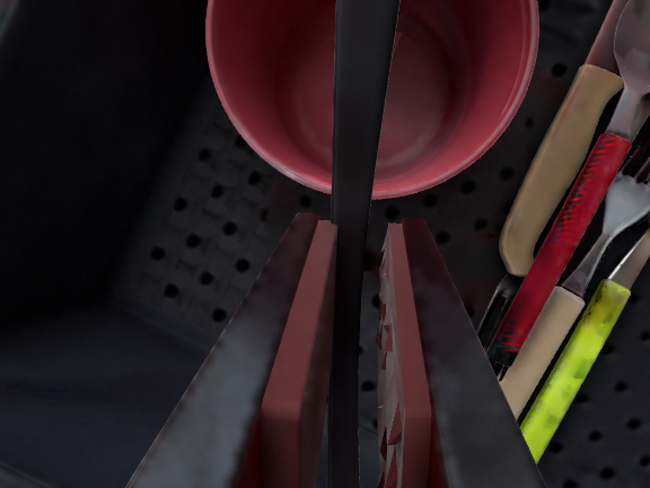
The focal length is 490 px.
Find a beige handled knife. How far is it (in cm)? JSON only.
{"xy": [591, 79], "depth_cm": 21.2}
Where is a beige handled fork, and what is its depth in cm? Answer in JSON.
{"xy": [530, 367], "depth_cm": 22.1}
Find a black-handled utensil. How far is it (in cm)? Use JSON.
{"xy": [366, 58], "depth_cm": 7.0}
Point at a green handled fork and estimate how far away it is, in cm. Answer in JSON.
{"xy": [605, 317], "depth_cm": 21.9}
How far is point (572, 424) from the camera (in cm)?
23.1
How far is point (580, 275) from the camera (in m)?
0.223
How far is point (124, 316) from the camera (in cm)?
23.1
